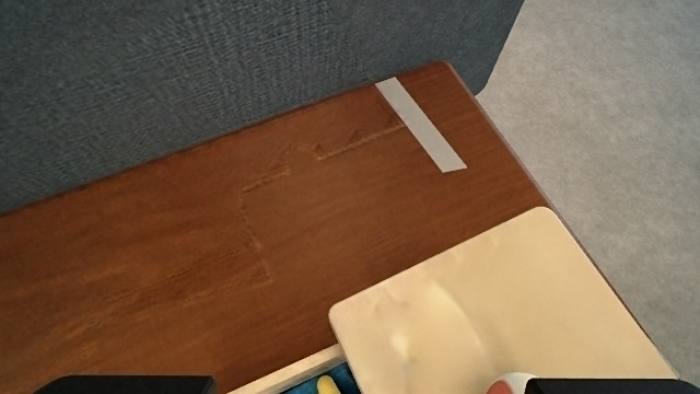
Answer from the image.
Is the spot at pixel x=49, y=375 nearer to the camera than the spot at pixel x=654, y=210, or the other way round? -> the spot at pixel x=49, y=375
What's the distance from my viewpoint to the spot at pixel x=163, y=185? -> 37.3 cm
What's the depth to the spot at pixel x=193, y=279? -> 33.7 cm
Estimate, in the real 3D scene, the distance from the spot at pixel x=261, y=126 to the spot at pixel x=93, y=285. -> 19.3 cm
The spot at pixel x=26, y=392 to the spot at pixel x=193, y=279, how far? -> 13.2 cm
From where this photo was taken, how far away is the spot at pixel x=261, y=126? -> 40.1 cm
